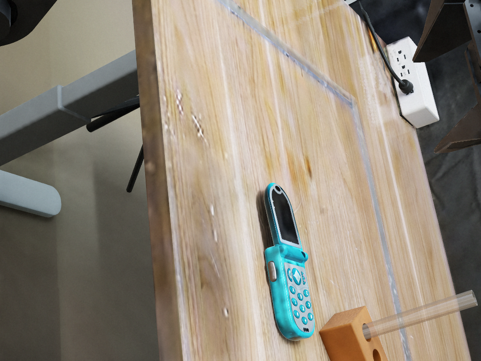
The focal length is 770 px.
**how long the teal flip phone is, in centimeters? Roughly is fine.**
16 cm

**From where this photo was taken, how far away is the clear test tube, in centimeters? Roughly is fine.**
78 cm

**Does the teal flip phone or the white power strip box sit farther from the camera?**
The white power strip box

